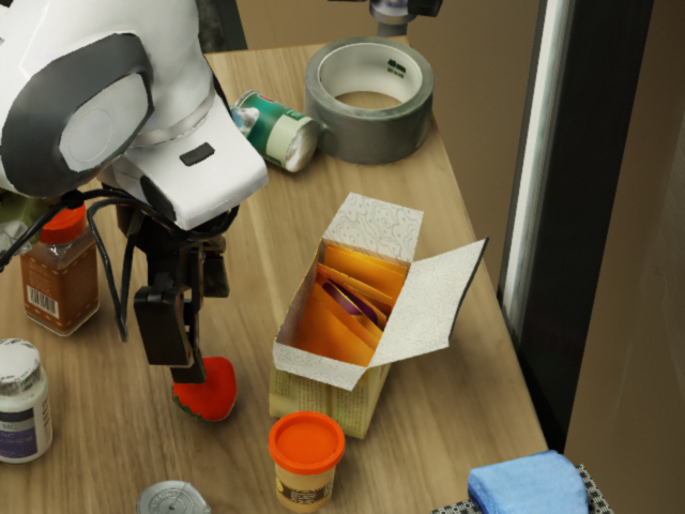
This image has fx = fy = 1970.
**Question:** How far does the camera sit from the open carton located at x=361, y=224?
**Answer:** 1.41 m.

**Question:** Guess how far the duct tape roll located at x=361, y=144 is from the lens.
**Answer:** 1.57 m.

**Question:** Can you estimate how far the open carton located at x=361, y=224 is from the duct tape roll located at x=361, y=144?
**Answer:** 0.18 m.

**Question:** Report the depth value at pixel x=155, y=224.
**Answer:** 1.23 m.

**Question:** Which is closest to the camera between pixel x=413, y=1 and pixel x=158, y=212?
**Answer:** Pixel x=158, y=212.

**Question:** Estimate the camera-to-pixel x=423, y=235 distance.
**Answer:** 1.54 m.

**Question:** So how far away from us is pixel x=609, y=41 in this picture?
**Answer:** 1.31 m.

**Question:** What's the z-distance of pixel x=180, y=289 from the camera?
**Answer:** 1.24 m.

